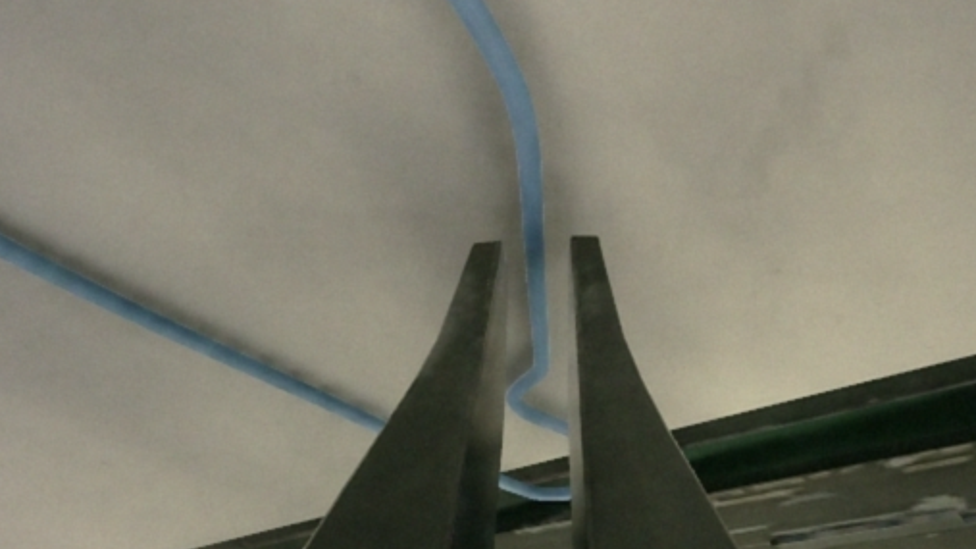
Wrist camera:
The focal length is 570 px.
**What forward advance puts the fingertips level with point column 942, row 426? Roughly is fine. Don't use digits.**
two centimetres

**Along the tool's pointing axis, how far past the tip is point column 755, row 176? Roughly is fine. Don't use digits.**
one centimetre

**what sideways move puts the gripper in line with point column 792, row 307? Roughly is fine. Don't use digits.**
right six centimetres

